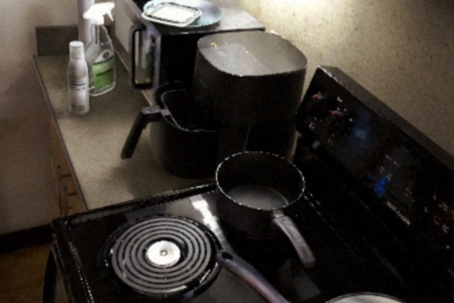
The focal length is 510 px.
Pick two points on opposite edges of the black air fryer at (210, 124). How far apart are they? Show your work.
True span ≈ 39.5 cm
Edge pixels: (202, 179), (226, 32)
Span in pixels = √((226 − 202)² + (179 − 32)²) = 149 px
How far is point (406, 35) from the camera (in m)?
1.089
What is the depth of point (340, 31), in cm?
127.4
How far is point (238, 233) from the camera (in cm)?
112.7
